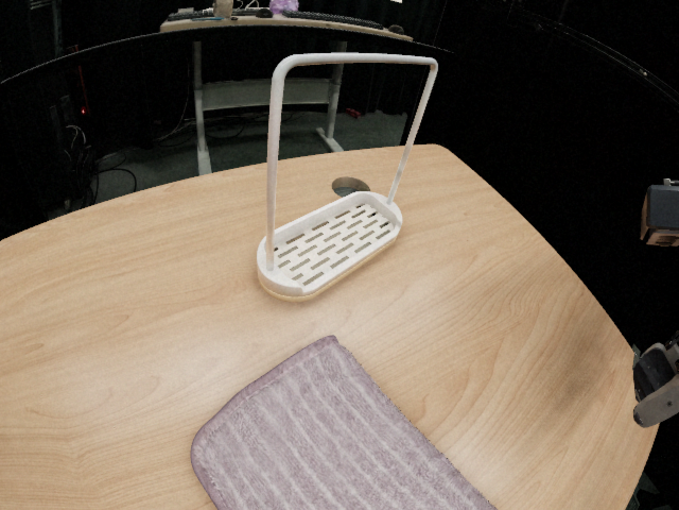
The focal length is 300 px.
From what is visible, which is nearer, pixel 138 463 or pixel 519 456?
pixel 138 463

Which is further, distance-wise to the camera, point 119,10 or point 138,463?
point 119,10

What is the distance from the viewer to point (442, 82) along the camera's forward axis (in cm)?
116.0

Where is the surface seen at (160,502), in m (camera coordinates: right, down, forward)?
(-0.117, 0.162, 0.126)

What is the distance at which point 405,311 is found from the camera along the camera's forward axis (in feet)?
0.862

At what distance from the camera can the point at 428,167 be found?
17.53 inches

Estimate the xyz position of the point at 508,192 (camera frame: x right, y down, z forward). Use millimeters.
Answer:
(851, -312, 1334)

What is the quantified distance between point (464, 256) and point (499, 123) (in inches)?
55.03

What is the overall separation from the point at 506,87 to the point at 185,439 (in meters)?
1.699

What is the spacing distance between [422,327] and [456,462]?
0.395 ft

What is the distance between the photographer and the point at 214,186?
33.2 cm

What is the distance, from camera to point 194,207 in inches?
11.95

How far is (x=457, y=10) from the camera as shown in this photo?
3.209 feet

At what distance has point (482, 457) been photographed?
0.593 feet

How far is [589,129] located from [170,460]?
4.922 feet

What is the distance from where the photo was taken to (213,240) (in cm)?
27.8

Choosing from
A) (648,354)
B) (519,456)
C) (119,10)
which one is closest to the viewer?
(648,354)
